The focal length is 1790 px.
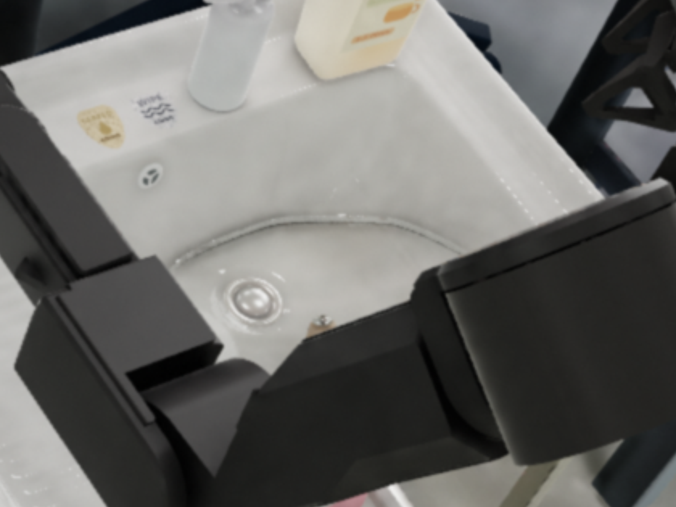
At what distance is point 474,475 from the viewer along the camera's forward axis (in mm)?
2399

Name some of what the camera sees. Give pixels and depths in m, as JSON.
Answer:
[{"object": "dish soap pump bottle", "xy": [380, 2], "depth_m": 1.612}, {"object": "white gooseneck tap", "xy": [239, 55], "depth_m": 1.564}]

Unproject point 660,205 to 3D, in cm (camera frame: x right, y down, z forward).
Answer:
(15.0, -2.2, 83.8)

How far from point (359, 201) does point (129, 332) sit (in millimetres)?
659

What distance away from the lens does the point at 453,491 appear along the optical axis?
2.373 metres

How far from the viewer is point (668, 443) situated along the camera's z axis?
2.292 meters

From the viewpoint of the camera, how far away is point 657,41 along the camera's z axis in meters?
1.411

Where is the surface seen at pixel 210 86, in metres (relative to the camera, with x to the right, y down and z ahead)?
(-0.114, -0.149, 1.596)

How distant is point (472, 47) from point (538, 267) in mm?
936

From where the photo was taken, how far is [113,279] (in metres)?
1.167

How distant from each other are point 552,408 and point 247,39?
78.6 centimetres

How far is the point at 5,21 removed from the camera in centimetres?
177.8

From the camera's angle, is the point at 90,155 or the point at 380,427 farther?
the point at 90,155

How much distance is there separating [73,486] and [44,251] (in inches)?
9.87

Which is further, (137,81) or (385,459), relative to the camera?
(137,81)

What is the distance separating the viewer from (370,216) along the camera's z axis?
5.803 feet

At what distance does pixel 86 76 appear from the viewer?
1578mm
